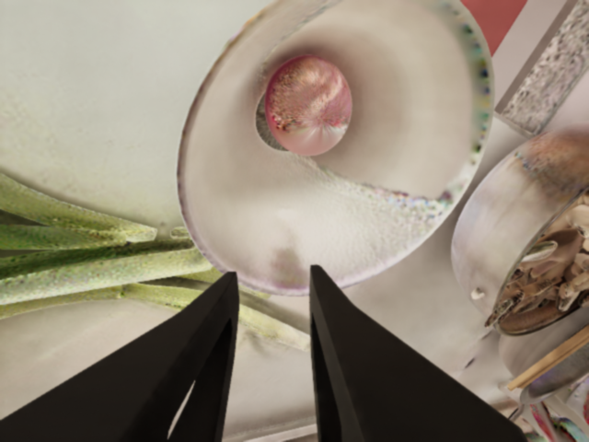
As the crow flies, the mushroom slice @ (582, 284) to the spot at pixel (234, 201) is 25.1 cm.
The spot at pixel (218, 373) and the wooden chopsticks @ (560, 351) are 42.9 cm apart.
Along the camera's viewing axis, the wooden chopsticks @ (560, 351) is 39.2 cm out.
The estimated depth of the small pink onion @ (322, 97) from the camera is 16.4 cm.
